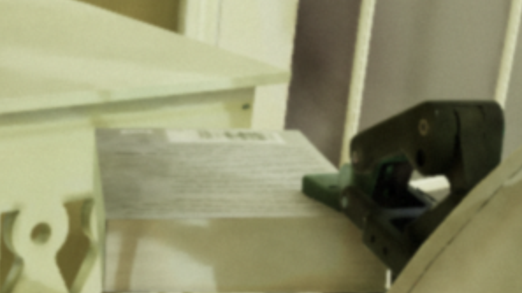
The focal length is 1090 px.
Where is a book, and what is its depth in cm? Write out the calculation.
Position in the image: (210, 200)
Endpoints: (95, 211), (337, 211)
Size in pixels = 337 − 95 = 242 px
True size ≈ 9.2 cm
Distance = focal length × true size / size in pixels = 1090 × 9.2 / 242 = 41.4 cm
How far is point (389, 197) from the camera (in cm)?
39.5
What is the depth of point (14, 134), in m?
0.66
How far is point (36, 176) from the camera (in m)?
0.68
